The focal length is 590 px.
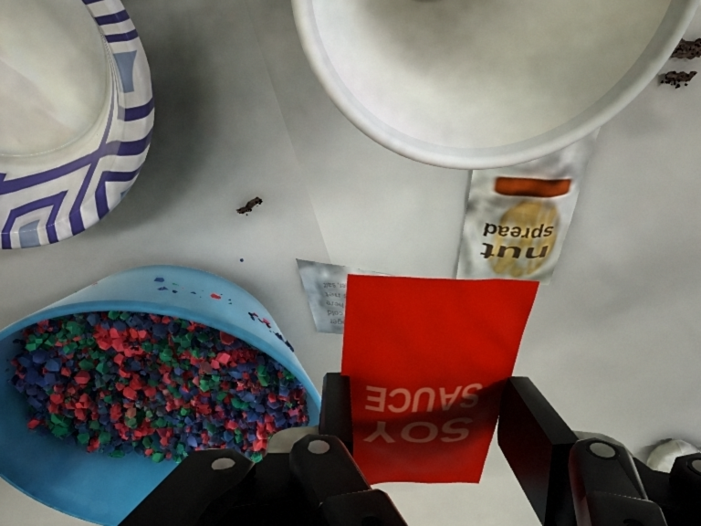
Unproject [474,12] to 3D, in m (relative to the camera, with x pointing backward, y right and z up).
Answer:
(-0.210, 0.044, 0.089)

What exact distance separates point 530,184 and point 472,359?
0.484 feet

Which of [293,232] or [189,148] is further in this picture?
[293,232]

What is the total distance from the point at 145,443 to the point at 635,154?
12.13 inches

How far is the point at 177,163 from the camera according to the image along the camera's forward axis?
275 mm

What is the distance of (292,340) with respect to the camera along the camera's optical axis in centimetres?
34.5

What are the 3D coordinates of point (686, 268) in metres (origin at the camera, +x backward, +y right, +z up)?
(-0.319, 0.180, -0.003)

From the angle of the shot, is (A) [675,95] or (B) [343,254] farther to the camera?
(B) [343,254]

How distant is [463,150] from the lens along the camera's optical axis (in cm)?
15.2

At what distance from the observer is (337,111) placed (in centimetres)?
26.1

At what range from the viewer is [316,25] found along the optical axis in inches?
5.24

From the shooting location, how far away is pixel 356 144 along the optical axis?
0.889 feet

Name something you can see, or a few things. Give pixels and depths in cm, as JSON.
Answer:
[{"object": "red packet", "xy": [434, 364], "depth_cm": 15.4}]

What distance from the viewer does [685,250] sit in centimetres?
31.2

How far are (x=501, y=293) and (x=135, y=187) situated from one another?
20.0 centimetres

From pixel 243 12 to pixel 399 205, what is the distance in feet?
0.369

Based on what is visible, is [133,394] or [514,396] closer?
[514,396]

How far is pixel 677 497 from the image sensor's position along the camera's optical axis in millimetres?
116
